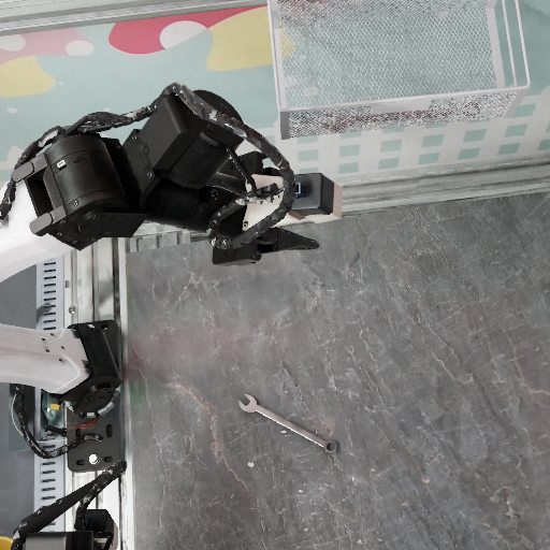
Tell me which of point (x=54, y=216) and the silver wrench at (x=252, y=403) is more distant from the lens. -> silver wrench at (x=252, y=403)
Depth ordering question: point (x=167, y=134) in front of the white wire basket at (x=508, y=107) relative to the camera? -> yes
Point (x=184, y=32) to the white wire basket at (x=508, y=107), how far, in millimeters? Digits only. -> 369
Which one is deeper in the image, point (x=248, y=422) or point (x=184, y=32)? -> point (x=248, y=422)
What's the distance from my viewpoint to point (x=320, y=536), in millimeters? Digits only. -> 1063
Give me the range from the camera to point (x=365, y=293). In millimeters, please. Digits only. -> 1185
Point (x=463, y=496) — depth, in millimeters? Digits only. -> 1071
